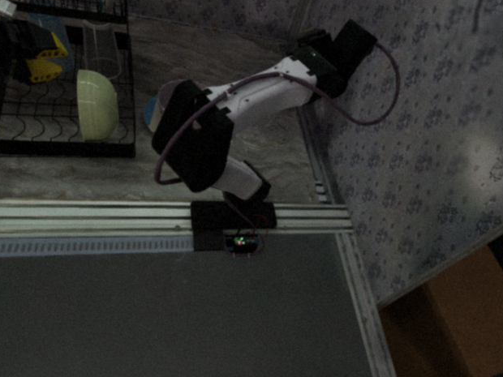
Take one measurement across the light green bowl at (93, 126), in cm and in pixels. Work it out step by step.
Real span ≈ 8.4 cm
Opposite edges: (77, 106), (118, 104)
Apparent span = sqrt((118 - 77)^2 + (106 - 104)^2) = 41 px
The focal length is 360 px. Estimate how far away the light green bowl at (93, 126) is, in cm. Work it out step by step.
Distance = focal length * real span / apparent span = 360 * 8.4 / 41 = 73.8 cm
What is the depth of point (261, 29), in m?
1.303
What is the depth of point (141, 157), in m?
0.878
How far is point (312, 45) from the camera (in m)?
0.702
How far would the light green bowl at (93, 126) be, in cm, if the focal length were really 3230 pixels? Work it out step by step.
Distance = focal length * real span / apparent span = 3230 * 8.4 / 41 = 661.8 cm
